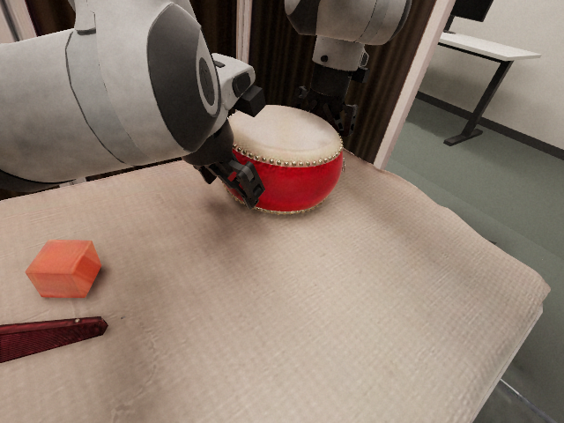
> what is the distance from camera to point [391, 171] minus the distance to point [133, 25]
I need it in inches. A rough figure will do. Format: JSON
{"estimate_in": 76}
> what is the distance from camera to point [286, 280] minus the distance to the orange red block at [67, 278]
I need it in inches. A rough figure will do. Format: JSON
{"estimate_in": 3}
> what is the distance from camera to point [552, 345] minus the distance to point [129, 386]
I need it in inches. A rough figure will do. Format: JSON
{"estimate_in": 35}
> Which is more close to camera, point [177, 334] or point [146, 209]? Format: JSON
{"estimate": "point [177, 334]"}
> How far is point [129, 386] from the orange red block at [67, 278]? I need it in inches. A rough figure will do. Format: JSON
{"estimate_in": 6}
